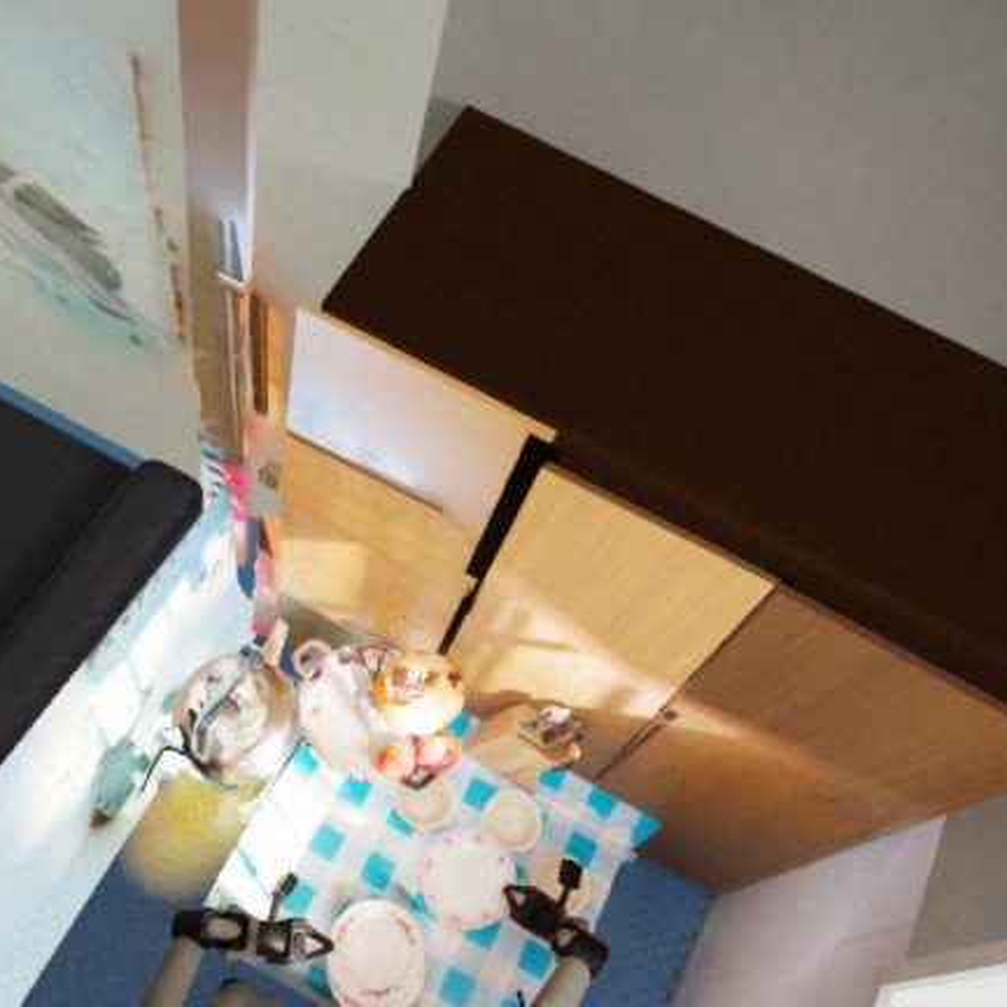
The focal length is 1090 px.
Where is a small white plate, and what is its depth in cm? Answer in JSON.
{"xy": [395, 945], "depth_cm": 191.0}
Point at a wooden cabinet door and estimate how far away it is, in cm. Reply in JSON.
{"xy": [569, 586], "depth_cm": 156.0}
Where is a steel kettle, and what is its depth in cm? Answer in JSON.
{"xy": [236, 761], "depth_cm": 197.9}
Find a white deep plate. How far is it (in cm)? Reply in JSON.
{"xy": [448, 889], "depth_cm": 198.5}
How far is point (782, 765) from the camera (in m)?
1.69
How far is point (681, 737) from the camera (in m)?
1.78
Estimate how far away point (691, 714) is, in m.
1.70
